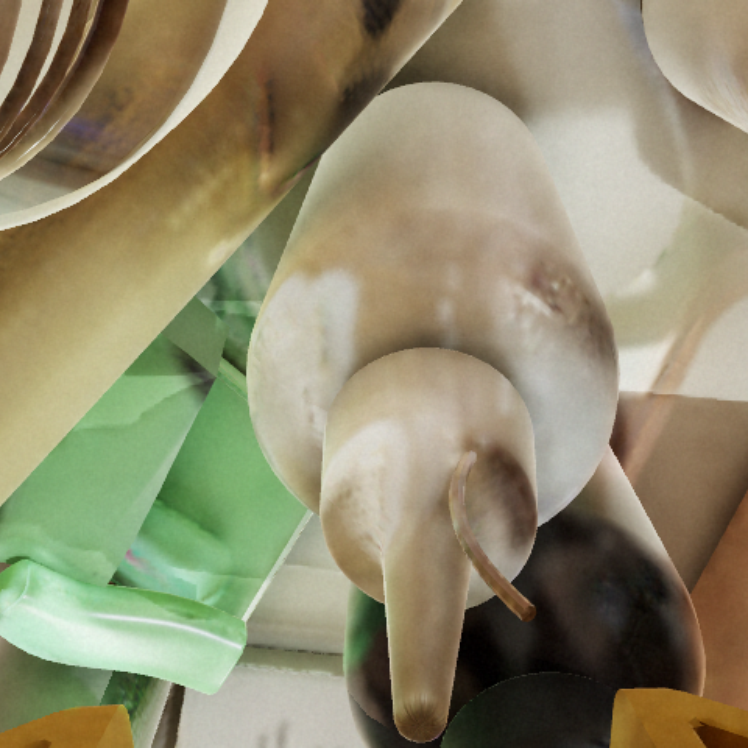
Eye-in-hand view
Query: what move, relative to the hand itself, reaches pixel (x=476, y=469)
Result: right 1.0 centimetres, up 1.5 centimetres, forward 1.8 centimetres
